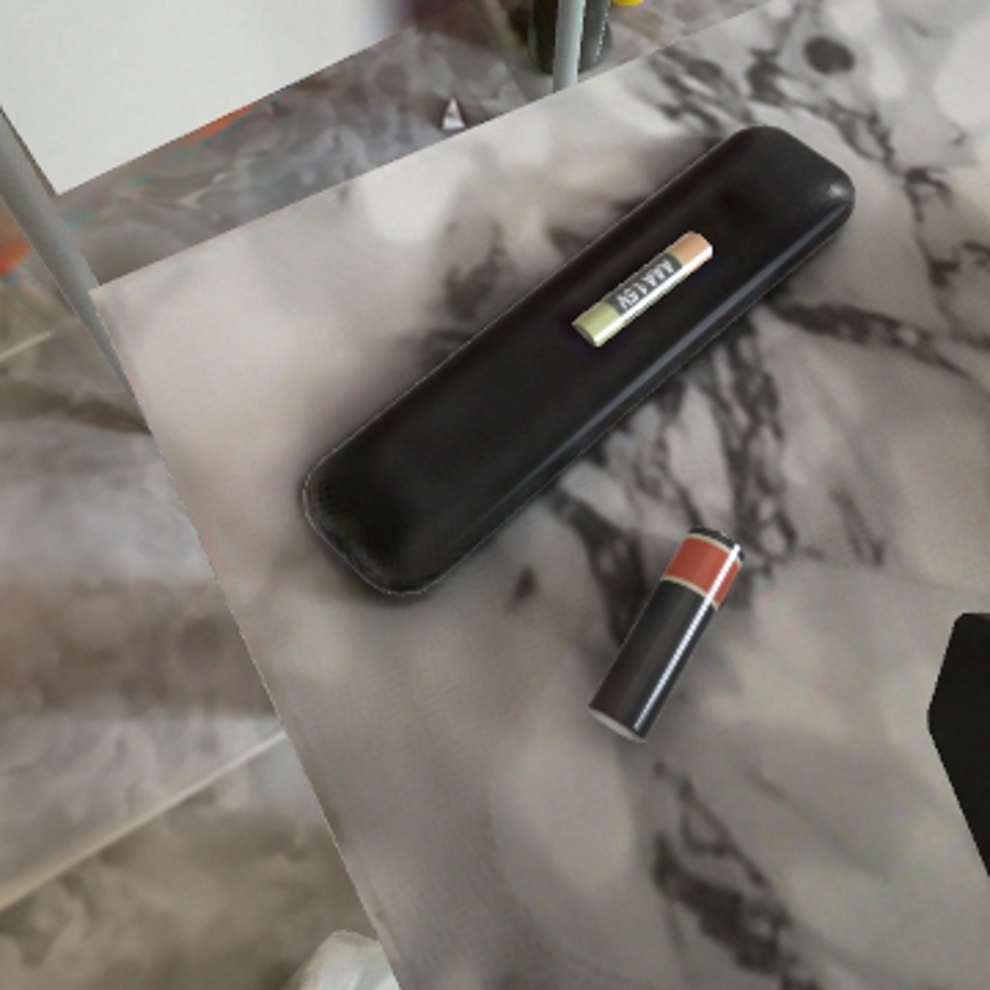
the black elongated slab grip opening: 1.6 inches.
